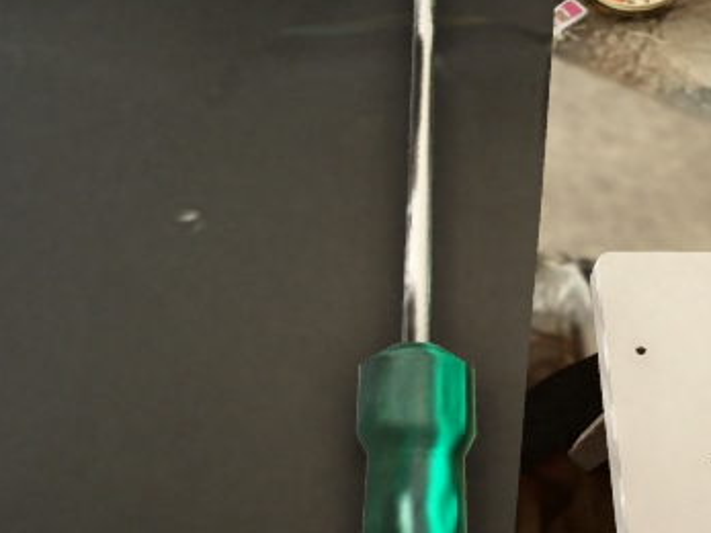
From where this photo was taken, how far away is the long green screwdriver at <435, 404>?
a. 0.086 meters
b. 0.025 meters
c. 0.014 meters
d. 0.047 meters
a. 0.086 meters
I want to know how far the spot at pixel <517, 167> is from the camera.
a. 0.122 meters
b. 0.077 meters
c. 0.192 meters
a. 0.122 meters
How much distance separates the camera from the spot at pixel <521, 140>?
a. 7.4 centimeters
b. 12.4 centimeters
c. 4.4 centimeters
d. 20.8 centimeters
b. 12.4 centimeters
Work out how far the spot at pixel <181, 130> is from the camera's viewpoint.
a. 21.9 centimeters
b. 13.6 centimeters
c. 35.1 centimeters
b. 13.6 centimeters
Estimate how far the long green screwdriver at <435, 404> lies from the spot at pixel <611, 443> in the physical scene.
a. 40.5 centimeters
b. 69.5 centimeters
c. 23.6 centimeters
c. 23.6 centimeters
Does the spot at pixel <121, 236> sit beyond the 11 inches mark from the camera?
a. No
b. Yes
a. No
